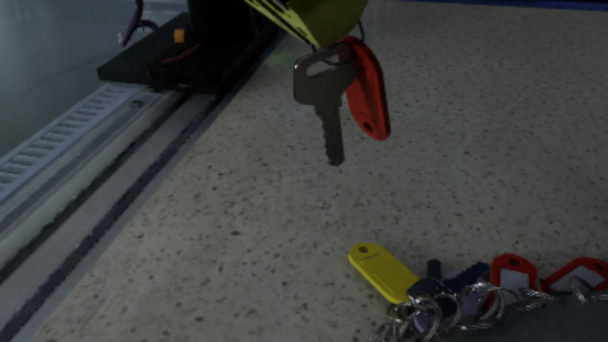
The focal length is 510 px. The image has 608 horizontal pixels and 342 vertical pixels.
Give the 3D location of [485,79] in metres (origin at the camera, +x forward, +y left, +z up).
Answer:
(0.463, -0.166, 0.083)

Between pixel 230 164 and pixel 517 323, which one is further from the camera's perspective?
pixel 230 164

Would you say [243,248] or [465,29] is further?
[465,29]

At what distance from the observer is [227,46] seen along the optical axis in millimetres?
482

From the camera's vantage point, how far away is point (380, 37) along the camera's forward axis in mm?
562

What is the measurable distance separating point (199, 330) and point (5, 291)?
0.108 metres

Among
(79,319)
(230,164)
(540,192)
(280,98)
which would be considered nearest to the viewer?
(79,319)

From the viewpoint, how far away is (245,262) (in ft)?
0.887

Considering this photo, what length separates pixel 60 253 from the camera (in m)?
0.279

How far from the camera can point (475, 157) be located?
1.163 feet

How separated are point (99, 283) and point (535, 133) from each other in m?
0.317

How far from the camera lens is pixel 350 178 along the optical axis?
0.334 meters

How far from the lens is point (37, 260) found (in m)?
0.274

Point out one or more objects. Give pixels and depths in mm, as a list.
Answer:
- red key tag (365, 70): 176 mm

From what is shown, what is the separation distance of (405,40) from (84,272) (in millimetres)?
415

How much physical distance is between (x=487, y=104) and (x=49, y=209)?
0.339 metres

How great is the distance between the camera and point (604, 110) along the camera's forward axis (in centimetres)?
41.1

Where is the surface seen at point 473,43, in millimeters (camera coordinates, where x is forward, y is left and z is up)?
(543, -181, 136)
